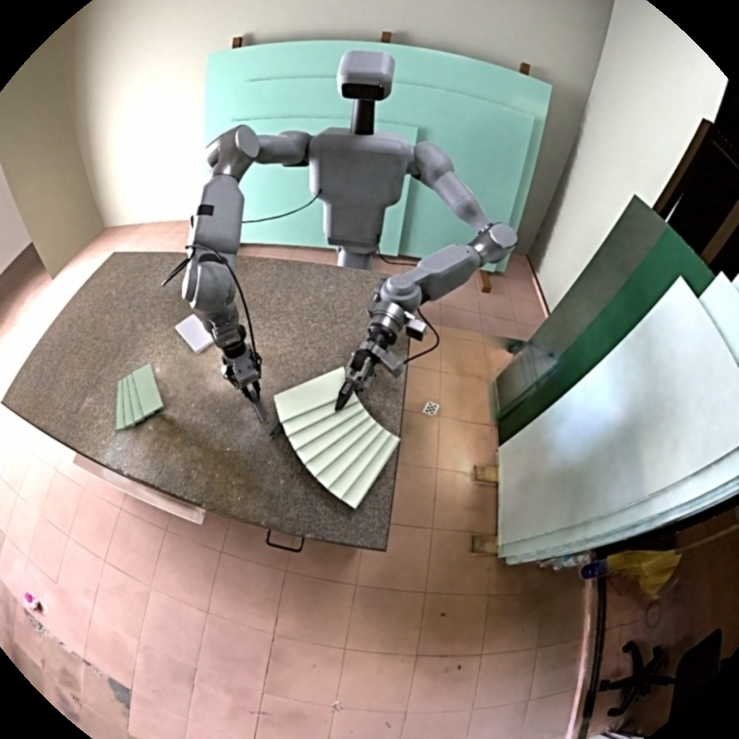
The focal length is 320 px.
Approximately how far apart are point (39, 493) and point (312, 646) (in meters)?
1.699

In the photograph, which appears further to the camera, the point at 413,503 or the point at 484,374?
the point at 484,374

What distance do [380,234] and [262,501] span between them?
0.902 metres

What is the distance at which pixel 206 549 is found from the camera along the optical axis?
3.573 ft

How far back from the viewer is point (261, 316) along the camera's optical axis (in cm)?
90.2

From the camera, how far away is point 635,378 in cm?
71.9

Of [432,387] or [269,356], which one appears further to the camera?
[432,387]

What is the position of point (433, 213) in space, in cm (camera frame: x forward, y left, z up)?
(211.4, -46.8, 114.0)

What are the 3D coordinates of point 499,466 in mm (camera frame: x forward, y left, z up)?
(1445, -644, -483)

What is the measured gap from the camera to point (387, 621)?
3.277 feet

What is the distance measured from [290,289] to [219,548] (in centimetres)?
109.4

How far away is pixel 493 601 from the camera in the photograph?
105.6 centimetres

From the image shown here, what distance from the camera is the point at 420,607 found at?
1043 millimetres

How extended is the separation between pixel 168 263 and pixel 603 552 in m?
2.361

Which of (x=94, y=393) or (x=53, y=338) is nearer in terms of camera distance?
(x=94, y=393)

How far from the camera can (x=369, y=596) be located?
3.484 ft

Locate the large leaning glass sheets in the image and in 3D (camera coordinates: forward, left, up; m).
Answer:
(600, 462), at (0.787, -0.727, -0.294)

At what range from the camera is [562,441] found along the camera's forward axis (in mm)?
1009
